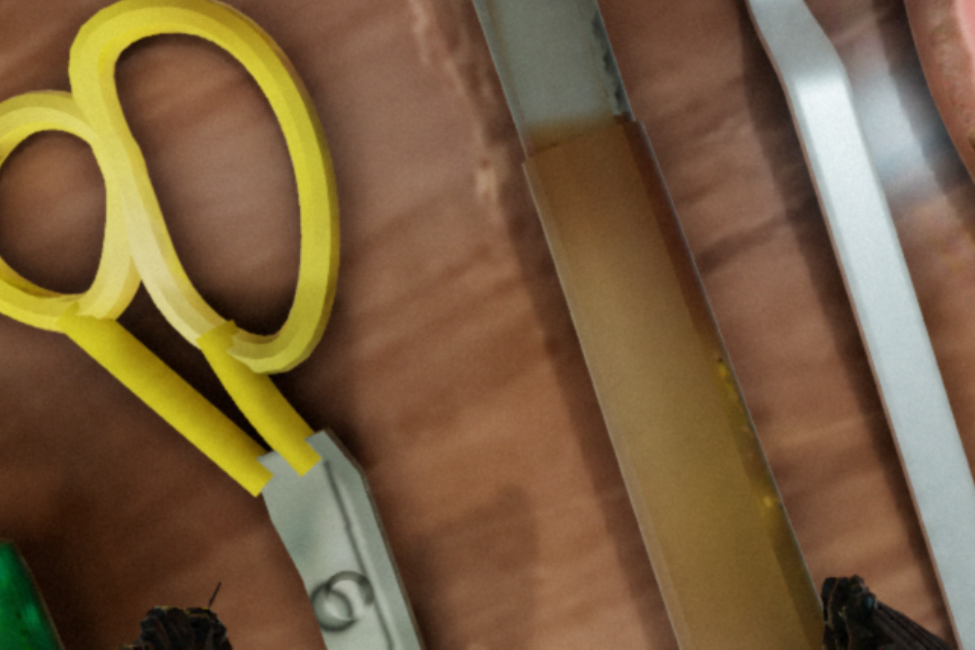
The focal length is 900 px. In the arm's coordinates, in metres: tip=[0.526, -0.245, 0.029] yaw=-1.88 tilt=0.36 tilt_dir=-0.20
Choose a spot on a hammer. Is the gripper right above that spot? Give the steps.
Hammer: at (576, 165)
Spot straight below the gripper: (547, 442)
Error right in the image ≈ 0.008 m
Error up in the image ≈ 0.058 m
Image right, in the arm's axes = (cos(yaw), sin(yaw)) = (cos(-1.88), sin(-1.88)) = (-0.304, -0.953)
Image up, in the arm's axes = (-sin(yaw), cos(yaw)) = (0.953, -0.304)
Move = error right × image right + error up × image up = 0.008 × (-0.304, -0.953) + 0.058 × (0.953, -0.304) = (0.053, -0.025) m
Goal = tip + move = (0.526, -0.245) + (0.053, -0.025) = (0.579, -0.270) m
Length of the move = √(0.053² + (-0.025)²) = 0.059 m
Lined up (within 0.02 m)? 0.059 ≥ 0.02, so no
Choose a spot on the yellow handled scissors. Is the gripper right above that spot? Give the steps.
Yellow handled scissors: at (357, 550)
Spot straight below the gripper: (547, 442)
Error right in the image ≈ -0.041 m
Error up in the image ≈ -0.020 m
Image right, in the arm's axes = (cos(yaw), sin(yaw)) = (cos(-1.88), sin(-1.88)) = (-0.304, -0.953)
Image up, in the arm's axes = (-sin(yaw), cos(yaw)) = (0.953, -0.304)
Move = error right × image right + error up × image up = -0.041 × (-0.304, -0.953) + (-0.020) × (0.953, -0.304) = (-0.007, 0.045) m
Goal = tip + move = (0.526, -0.245) + (-0.007, 0.045) = (0.519, -0.200) m
Length of the move = √((-0.007)² + 0.045²) = 0.046 m
Lined up (within 0.02 m)? 0.046 ≥ 0.02, so no
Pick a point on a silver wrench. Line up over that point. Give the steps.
Silver wrench: at (928, 447)
Spot straight below the gripper: (547, 442)
Error right in the image ≈ 0.081 m
Error up in the image ≈ 0.000 m
Image right, in the arm's axes = (cos(yaw), sin(yaw)) = (cos(-1.88), sin(-1.88)) = (-0.304, -0.953)
Image up, in the arm's axes = (-sin(yaw), cos(yaw)) = (0.953, -0.304)
Move = error right × image right + error up × image up = 0.081 × (-0.304, -0.953) + 0.000 × (0.953, -0.304) = (-0.025, -0.077) m
Goal = tip + move = (0.526, -0.245) + (-0.025, -0.077) = (0.501, -0.322) m
Length of the move = √((-0.025)² + (-0.077)²) = 0.081 m
Lined up to begin with (within 0.02 m)? 0.081 ≥ 0.02, so no
